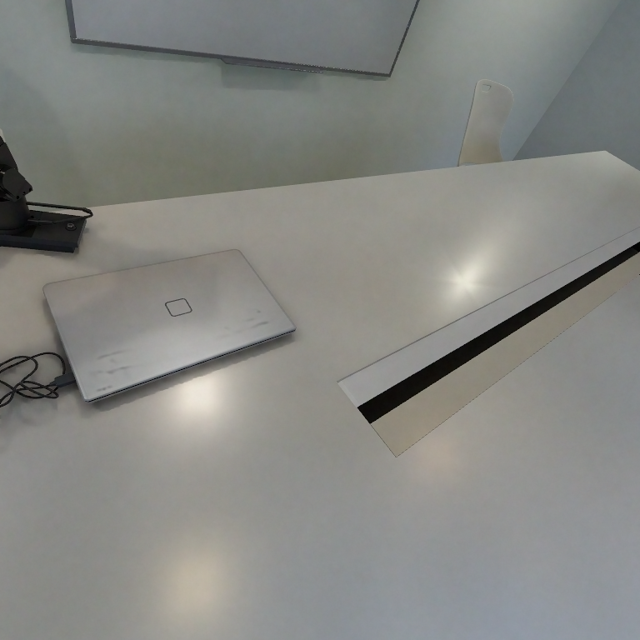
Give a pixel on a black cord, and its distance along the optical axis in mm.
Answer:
(13, 390), 472 mm

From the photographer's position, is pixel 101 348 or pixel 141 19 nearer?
pixel 101 348

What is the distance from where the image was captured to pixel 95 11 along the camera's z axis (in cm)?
146.0

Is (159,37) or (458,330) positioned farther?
(159,37)

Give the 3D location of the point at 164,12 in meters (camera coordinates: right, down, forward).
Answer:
(-0.632, -1.253, 1.587)

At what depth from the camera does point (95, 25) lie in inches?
58.64

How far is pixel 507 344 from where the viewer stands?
2.780 ft

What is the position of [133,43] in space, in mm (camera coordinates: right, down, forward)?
(-765, -1135, 1602)

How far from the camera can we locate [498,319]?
896 millimetres

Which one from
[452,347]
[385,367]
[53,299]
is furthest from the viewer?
[452,347]

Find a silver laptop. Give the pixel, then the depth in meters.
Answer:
(206, 302), 0.648 meters

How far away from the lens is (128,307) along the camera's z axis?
59.7 centimetres

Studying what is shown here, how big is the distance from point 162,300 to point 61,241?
199mm

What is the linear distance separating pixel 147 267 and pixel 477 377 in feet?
2.080

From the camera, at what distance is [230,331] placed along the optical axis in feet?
2.043

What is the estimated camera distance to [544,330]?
0.924m

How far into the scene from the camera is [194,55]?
176.3cm

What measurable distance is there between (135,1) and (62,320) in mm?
1601

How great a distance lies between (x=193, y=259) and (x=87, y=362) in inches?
10.31
